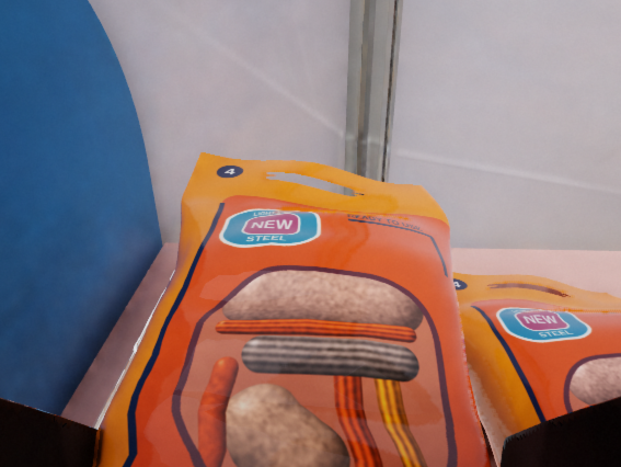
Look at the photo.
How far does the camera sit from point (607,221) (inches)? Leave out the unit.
13.6

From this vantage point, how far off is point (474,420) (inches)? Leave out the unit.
3.1

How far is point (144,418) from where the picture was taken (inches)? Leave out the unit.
3.0

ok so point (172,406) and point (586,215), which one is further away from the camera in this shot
point (586,215)

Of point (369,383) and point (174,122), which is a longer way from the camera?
point (174,122)

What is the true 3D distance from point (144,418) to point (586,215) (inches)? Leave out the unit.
13.9

